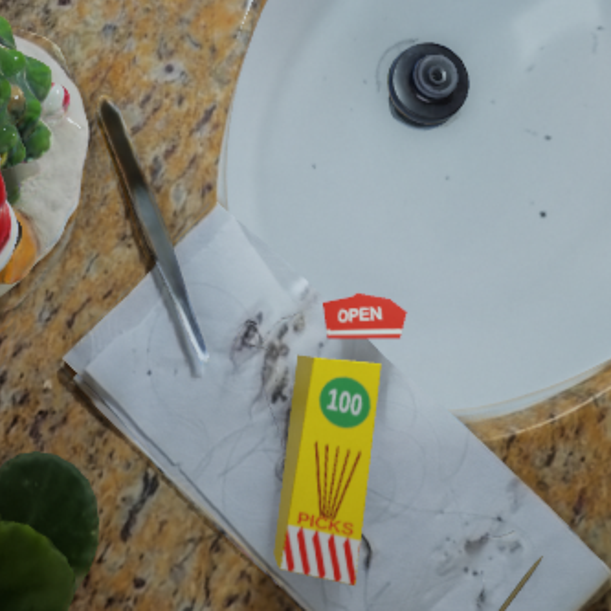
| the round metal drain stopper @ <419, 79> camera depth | 57.1 cm. |
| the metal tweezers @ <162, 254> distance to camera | 39.6 cm. |
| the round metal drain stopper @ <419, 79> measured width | 4.9 cm. |
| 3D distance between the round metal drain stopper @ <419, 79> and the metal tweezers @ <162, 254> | 24.2 cm. |
